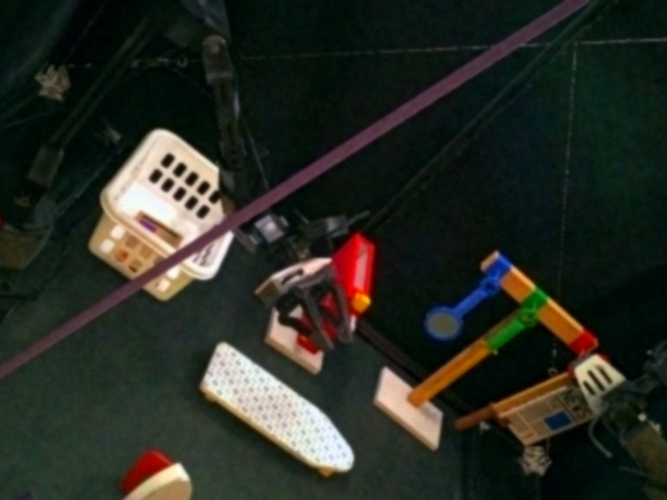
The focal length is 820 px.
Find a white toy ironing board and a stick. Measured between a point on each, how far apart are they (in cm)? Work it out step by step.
White toy ironing board: pixel (219, 383), depth ≈ 120.7 cm
Stick: pixel (559, 382), depth ≈ 134.5 cm
Offset in the image plane ≈ 53.7 cm
Depth offset = 134.5 - 120.7 = 13.8 cm
Straight-line distance = √(offset in the image plane² + depth offset²) = √(53.7² + 13.8²) = 55.4 cm
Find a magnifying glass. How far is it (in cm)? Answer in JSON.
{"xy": [442, 325], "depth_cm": 138.9}
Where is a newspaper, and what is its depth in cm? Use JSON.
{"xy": [565, 410], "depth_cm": 137.4}
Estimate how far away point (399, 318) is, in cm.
158.5
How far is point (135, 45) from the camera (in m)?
0.91
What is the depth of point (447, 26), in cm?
126.5
